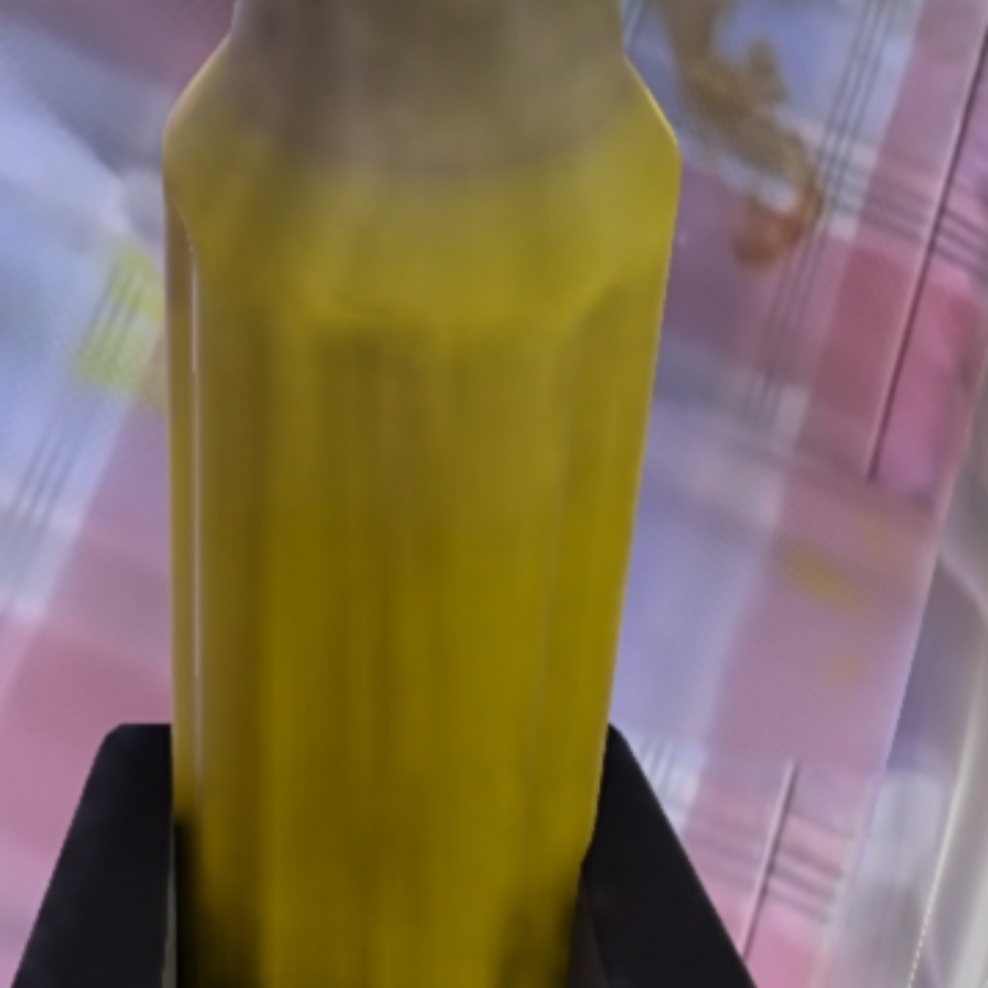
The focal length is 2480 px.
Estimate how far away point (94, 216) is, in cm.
36.5
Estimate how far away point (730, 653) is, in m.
0.38
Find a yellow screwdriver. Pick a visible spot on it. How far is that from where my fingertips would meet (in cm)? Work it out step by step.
Where the fingertips would meet: pixel (358, 784), depth ≈ 12.7 cm
Yellow screwdriver: pixel (408, 460), depth ≈ 9.1 cm
Forward = object depth - fingertip depth = 9.1 - 12.7 = -3.6 cm
Right of the fingertips ≈ 0.0 cm
Down from the fingertips ≈ -1.9 cm
Distance = sqrt(forward^2 + right^2 + down^2) = sqrt((-3.6)^2 + 0.0^2 + (-1.9)^2) = 4.1 cm
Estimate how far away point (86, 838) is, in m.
0.11
